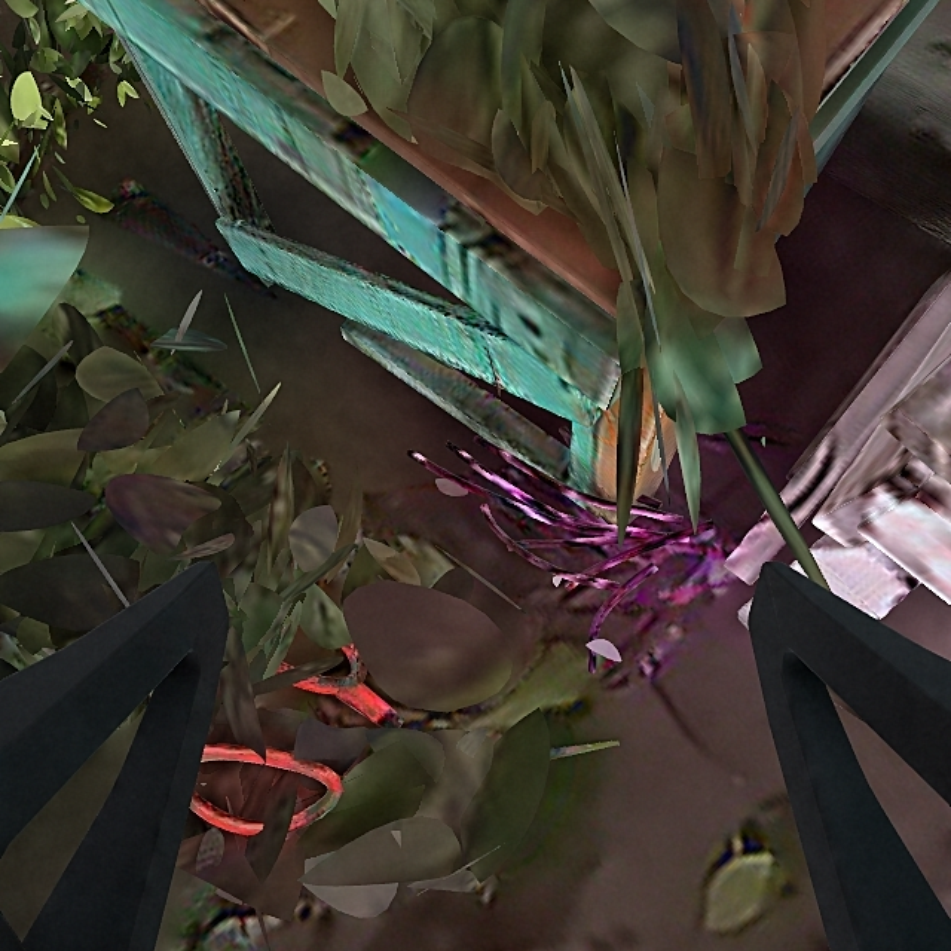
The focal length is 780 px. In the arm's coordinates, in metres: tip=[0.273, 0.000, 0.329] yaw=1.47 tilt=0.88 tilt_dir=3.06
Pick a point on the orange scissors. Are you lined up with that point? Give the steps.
Orange scissors: pixel (229, 749)
Where the gripper would land if lowered vertically: (487, 661)
Error right in the image ≈ -0.128 m
Error up in the image ≈ -0.042 m
Image right, in the arm's axes = (cos(yaw), sin(yaw)) = (cos(1.47), sin(1.47)) = (0.101, 0.995)
Image up, in the arm's axes = (-sin(yaw), cos(yaw)) = (-0.995, 0.101)
Move = error right · image right + error up · image up = -0.128 · (0.101, 0.995) + (-0.042) · (-0.995, 0.101) = (0.029, -0.132) m
Goal = tip + move = (0.273, 0.000) + (0.029, -0.132) = (0.302, -0.132) m
Length of the move = √(0.029² + (-0.132)²) = 0.135 m
Lined up (within 0.02 m)? 0.135 ≥ 0.02, so no
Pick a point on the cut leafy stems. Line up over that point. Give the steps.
Cut leafy stems: pixel (730, 161)
Where the gripper would land if lowered vertically: (487, 661)
Error right in the image ≈ 0.052 m
Error up in the image ≈ 0.093 m
Image right, in the arm's axes = (cos(yaw), sin(yaw)) = (cos(1.47), sin(1.47)) = (0.101, 0.995)
Image up, in the arm's axes = (-sin(yaw), cos(yaw)) = (-0.995, 0.101)
Move = error right · image right + error up · image up = 0.052 · (0.101, 0.995) + 0.093 · (-0.995, 0.101) = (-0.087, 0.061) m
Goal = tip + move = (0.273, 0.000) + (-0.087, 0.061) = (0.186, 0.061) m
Length of the move = √((-0.087)² + 0.061²) = 0.106 m
Lined up already (within 0.02 m)? 0.106 ≥ 0.02, so no
